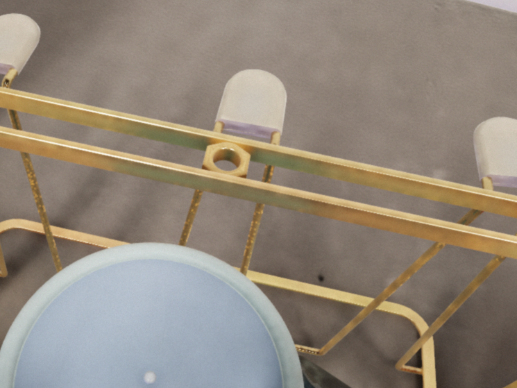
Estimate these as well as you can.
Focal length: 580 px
How should I move — left/right, up/down — so the gripper aims at the gold wire cup rack at x=511, y=145? 10.9 centimetres to the right, 4.3 centimetres up
Distance the end effector must still advance to draw even with the gold wire cup rack at x=511, y=145? 4.6 centimetres
